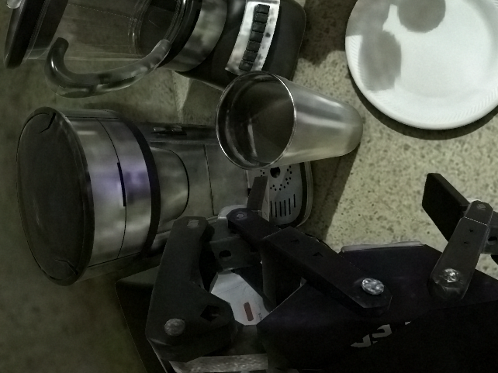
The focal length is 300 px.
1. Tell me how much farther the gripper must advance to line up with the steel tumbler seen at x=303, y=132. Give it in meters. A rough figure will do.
roughly 0.07 metres
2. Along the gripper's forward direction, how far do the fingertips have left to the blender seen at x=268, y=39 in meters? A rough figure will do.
roughly 0.24 metres
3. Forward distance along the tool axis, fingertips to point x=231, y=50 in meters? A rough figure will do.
roughly 0.24 metres
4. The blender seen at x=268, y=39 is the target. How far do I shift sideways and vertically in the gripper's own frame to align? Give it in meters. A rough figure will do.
left by 0.06 metres / up by 0.09 metres
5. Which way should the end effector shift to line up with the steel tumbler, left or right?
left
